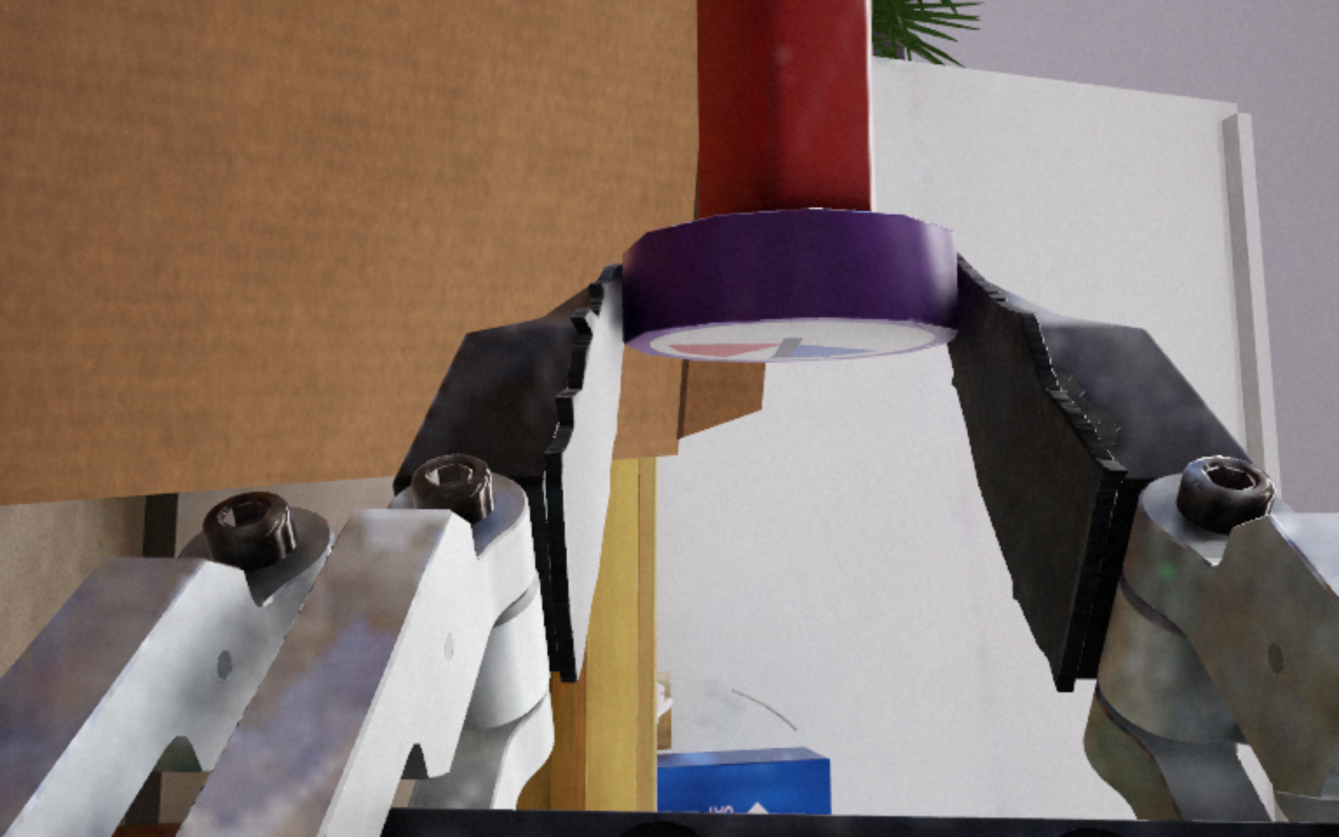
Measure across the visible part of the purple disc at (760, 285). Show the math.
True size ≈ 3.7 cm
Edges: (622, 290), (956, 280)
Size in the image = √((956 - 622)² + (290 - 280)²) = 334 px
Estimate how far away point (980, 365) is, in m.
0.109
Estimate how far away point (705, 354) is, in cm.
13.4
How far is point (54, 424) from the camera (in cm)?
21.0
